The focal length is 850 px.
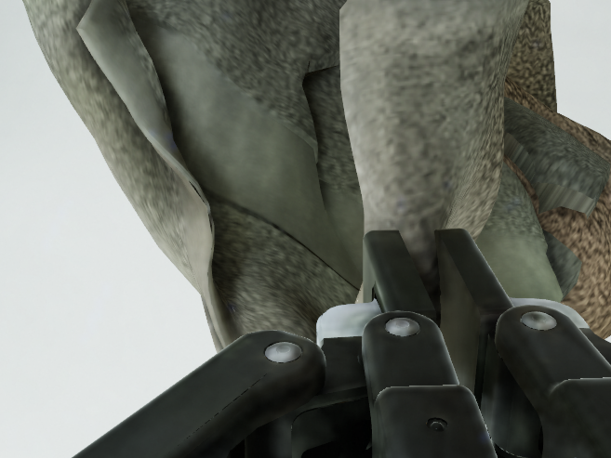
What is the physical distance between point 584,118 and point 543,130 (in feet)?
2.912

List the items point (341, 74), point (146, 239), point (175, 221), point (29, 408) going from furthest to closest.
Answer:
point (146, 239), point (29, 408), point (175, 221), point (341, 74)

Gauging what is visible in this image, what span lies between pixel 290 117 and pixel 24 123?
890 mm

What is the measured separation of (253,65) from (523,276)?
0.354ft

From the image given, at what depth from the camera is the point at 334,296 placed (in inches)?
9.66

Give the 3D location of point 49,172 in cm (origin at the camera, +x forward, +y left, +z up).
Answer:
(102.9, 30.9, 6.9)

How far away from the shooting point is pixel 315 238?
9.86 inches

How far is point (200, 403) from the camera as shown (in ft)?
0.356

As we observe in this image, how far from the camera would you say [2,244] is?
38.50 inches

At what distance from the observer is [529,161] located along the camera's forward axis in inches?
11.84

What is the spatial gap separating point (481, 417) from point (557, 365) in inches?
0.85

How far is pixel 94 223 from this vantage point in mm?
1002

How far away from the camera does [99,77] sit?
0.222 meters

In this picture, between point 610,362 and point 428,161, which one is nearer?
point 610,362

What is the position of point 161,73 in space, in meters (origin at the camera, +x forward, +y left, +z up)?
(0.234, 0.040, 0.043)

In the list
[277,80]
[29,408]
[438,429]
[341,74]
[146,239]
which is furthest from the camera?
[146,239]

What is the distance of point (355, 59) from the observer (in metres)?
0.171

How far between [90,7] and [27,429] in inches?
29.81

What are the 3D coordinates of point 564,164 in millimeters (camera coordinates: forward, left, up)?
(302, -92, 23)

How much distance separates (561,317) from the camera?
5.07 inches

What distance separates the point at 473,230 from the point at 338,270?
4.5cm

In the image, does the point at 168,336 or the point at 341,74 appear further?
the point at 168,336
